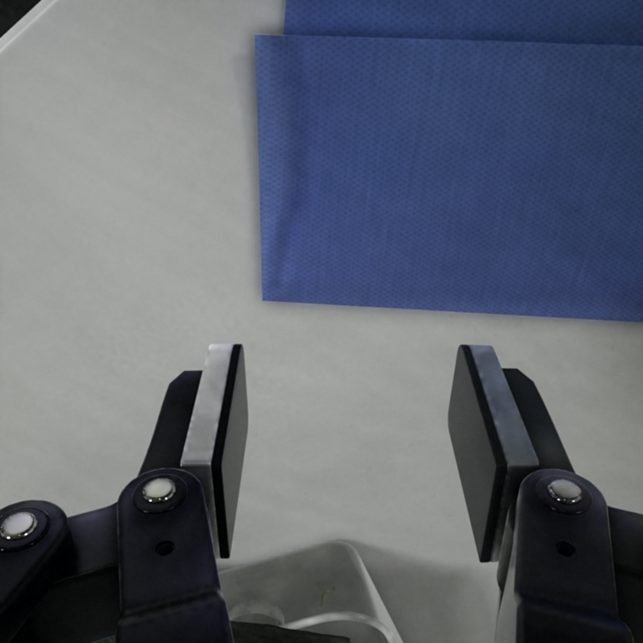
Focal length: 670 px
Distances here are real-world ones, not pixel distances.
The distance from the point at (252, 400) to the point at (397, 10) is 16.9 cm.
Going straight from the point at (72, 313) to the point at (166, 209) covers 6.2 cm.
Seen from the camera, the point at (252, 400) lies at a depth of 30.2 cm.
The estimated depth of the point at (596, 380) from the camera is 30.3 cm.
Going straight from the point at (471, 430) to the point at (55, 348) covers 21.7 cm.
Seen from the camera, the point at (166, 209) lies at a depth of 25.5 cm.
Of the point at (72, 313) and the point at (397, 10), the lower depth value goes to the point at (397, 10).
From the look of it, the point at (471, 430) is 12.0 cm from the camera.
